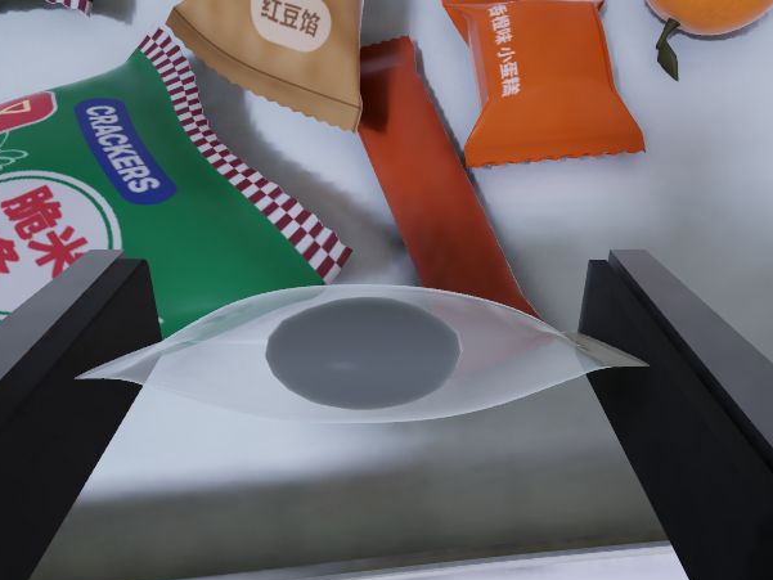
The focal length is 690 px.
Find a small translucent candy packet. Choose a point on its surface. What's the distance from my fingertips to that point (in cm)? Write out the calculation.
Where the fingertips would meet: at (367, 305), depth ≈ 8.2 cm
Small translucent candy packet: at (452, 365), depth ≈ 6.3 cm
Forward = object depth - fingertip depth = 6.3 - 8.2 = -1.9 cm
Right of the fingertips ≈ 0.8 cm
Down from the fingertips ≈ 0.7 cm
Total distance = sqrt(forward^2 + right^2 + down^2) = sqrt((-1.9)^2 + 0.8^2 + 0.7^2) = 2.2 cm
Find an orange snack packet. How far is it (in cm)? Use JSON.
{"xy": [522, 91], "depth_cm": 19.6}
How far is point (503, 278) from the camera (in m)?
0.184
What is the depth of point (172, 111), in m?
0.186
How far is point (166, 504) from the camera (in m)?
0.174
